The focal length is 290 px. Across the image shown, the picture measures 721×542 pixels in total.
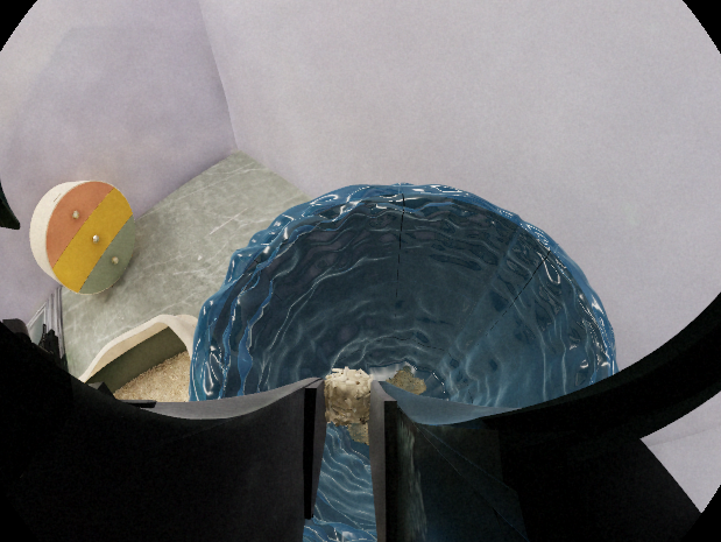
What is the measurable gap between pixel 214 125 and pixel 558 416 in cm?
91.0

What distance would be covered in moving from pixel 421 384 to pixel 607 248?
0.27 metres

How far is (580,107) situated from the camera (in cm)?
15.0

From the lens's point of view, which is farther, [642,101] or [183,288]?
[183,288]

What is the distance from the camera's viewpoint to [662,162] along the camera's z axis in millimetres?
118

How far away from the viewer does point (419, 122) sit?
0.29 meters

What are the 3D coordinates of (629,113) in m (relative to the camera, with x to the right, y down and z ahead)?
(0.193, -0.112, 0.120)

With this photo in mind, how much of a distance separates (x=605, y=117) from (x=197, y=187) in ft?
2.77

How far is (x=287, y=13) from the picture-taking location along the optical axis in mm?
289

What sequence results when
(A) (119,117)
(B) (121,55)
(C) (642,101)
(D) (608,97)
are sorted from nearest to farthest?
(C) (642,101) < (D) (608,97) < (B) (121,55) < (A) (119,117)

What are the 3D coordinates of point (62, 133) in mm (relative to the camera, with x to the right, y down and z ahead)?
(-701, -322, 361)

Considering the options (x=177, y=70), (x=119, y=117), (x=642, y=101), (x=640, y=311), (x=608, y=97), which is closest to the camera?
(x=642, y=101)

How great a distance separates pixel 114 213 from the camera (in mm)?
472

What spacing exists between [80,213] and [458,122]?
0.68 m

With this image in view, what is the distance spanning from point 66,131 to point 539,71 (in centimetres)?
87.5

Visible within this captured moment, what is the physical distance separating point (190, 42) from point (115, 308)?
67.2cm

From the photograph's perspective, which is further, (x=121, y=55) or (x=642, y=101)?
(x=121, y=55)

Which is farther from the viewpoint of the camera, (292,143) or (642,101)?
(292,143)

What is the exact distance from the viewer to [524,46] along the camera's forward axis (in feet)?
0.49

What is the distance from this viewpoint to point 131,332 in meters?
0.32

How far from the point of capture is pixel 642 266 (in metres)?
0.17

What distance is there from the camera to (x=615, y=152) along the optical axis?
14.8cm

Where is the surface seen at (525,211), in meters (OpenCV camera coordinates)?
(0.167, -0.060, 0.255)
